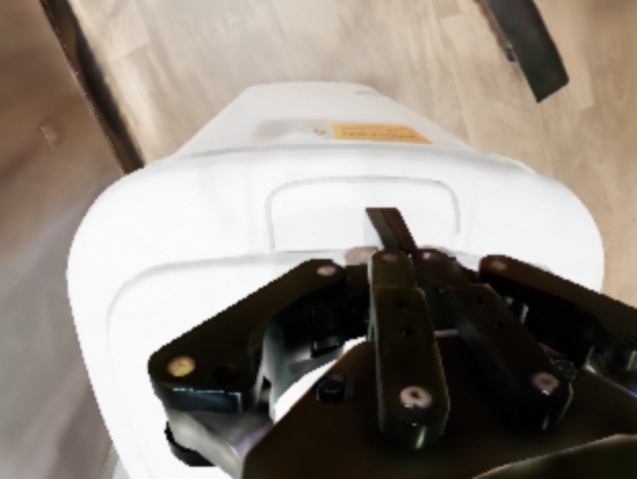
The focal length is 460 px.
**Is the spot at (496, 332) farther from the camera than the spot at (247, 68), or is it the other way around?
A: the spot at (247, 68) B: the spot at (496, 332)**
A: the spot at (247, 68)

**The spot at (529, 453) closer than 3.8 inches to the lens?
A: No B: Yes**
B: Yes

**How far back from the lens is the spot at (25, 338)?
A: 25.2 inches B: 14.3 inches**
B: 14.3 inches

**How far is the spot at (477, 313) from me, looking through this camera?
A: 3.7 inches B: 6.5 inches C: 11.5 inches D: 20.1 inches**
A: 3.7 inches

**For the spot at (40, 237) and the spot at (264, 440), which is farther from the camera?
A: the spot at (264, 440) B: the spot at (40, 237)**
B: the spot at (40, 237)

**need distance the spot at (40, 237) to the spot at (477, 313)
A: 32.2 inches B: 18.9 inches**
B: 18.9 inches

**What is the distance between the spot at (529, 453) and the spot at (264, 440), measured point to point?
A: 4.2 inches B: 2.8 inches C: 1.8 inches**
C: 1.8 inches

